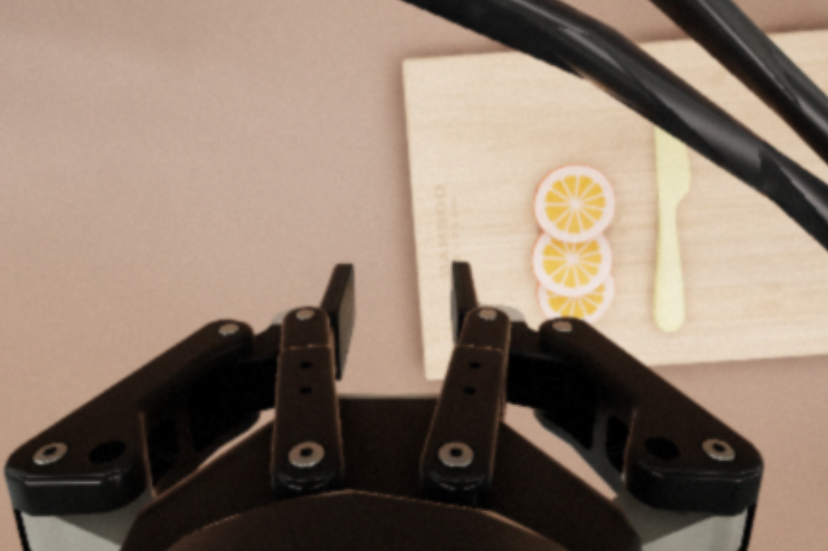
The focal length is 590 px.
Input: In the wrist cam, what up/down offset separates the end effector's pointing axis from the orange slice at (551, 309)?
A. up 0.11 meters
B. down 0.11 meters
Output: B
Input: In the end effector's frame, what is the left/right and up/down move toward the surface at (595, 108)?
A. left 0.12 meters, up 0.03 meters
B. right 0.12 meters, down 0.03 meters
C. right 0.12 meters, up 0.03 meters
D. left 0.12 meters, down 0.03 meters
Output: C
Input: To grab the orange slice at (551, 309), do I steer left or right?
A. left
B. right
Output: B
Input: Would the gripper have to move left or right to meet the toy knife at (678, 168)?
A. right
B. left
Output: A
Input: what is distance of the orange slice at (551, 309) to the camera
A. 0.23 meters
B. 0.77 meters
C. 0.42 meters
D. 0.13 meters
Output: C
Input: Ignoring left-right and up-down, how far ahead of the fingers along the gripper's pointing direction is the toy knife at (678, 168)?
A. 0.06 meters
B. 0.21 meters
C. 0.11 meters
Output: B
